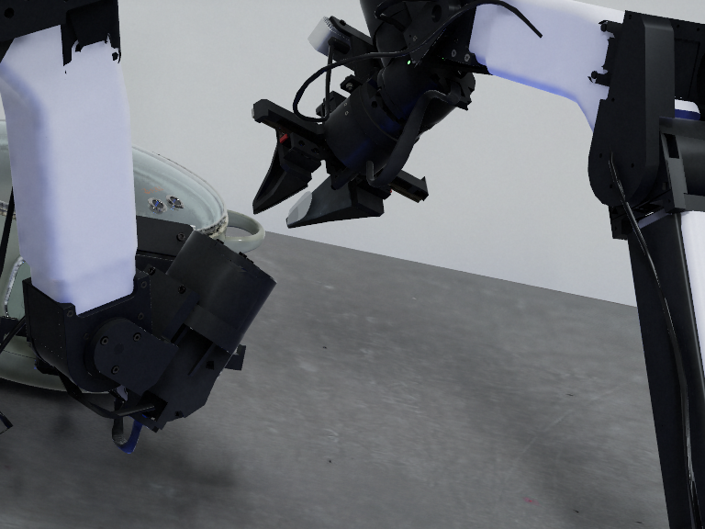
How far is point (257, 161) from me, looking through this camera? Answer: 2.03 meters
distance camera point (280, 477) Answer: 1.52 meters
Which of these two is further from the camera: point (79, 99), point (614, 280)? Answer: Point (614, 280)
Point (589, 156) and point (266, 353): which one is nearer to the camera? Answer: Point (589, 156)
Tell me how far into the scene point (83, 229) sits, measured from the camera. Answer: 1.19 meters
